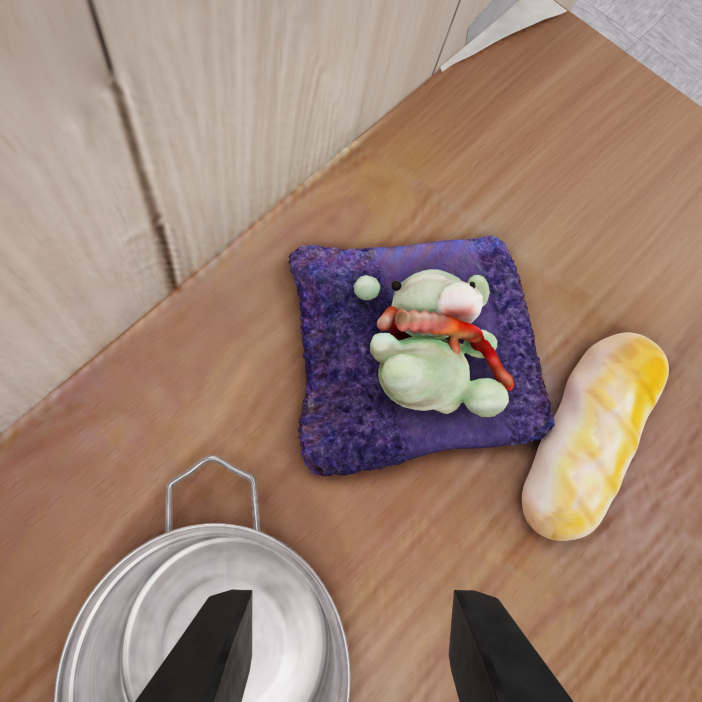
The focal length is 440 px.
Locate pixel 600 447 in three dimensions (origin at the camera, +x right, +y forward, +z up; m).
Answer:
(0.099, 0.175, -0.038)

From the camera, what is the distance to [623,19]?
1.177 m

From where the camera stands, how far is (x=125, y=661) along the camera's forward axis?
0.578ft

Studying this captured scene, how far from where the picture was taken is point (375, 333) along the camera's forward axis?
0.197 meters

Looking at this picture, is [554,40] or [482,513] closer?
[482,513]

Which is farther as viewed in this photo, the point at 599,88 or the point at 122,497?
the point at 599,88

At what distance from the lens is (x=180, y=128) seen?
15.2cm

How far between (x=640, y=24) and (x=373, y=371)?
1521 mm

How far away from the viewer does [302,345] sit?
0.212 m

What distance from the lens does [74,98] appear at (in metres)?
0.120

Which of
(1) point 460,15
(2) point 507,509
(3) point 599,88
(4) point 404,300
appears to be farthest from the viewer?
(3) point 599,88

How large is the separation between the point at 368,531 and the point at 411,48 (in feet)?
0.763

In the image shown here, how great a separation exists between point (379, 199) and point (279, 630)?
20.5 centimetres

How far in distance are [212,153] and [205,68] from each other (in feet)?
0.110

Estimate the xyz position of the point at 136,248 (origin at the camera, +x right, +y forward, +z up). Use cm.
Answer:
(-8.7, 18.0, 4.2)

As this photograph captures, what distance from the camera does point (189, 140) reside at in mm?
159

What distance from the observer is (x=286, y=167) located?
0.707ft
